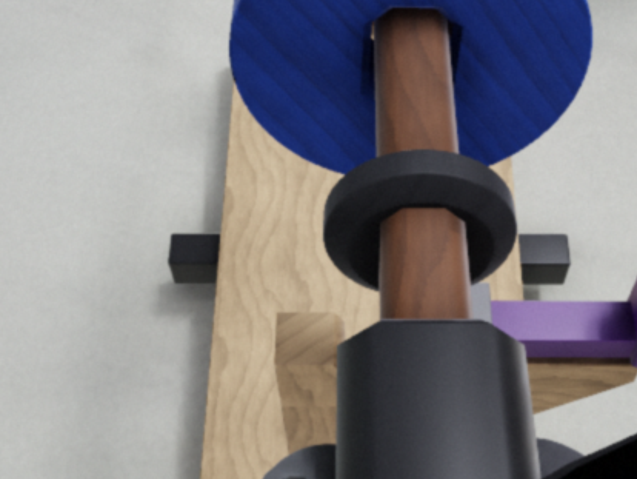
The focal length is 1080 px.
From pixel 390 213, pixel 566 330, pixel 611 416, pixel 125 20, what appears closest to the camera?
pixel 390 213

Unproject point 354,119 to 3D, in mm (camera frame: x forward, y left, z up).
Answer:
(164, -6, 18)

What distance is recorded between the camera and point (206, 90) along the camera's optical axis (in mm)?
485

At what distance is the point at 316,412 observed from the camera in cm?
23.8

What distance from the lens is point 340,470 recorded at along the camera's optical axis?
10.5 centimetres

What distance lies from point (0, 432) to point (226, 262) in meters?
0.106

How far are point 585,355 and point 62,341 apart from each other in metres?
0.259

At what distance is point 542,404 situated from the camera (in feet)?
0.762

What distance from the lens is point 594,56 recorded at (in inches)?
19.41

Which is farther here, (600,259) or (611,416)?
(600,259)

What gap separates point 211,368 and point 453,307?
0.264 m

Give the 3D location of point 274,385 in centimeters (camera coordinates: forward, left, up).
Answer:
(36.9, 1.5, -5.0)

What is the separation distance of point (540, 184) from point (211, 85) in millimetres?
152

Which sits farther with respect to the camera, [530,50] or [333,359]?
[333,359]

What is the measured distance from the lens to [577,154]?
465 mm

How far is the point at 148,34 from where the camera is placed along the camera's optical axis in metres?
0.502

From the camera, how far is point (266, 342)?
1.237 feet
